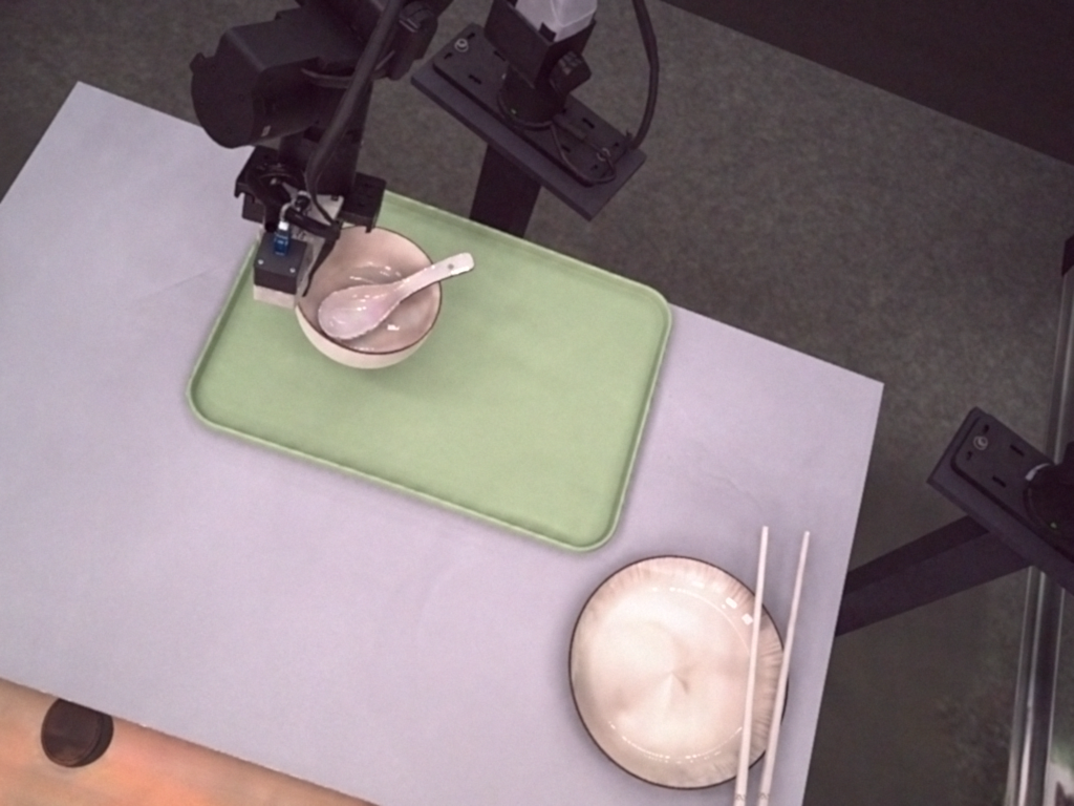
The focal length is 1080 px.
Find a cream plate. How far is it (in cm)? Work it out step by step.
Position in the image: (647, 644)
Endpoints: (645, 782), (669, 555)
Size in pixels = sqrt((669 - 645)**2 + (782 - 555)**2) = 228 px
Physical size ~ 18.1 cm
Distance from the camera = focal length * physical size / size in pixels = 1080 * 18.1 / 228 = 85.7 cm
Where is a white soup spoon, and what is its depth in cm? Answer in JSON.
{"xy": [348, 308], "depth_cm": 89.4}
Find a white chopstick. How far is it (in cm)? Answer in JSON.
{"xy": [745, 761], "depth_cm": 83.8}
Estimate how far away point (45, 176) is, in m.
0.95
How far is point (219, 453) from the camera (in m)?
0.89
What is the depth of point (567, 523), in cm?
91.9
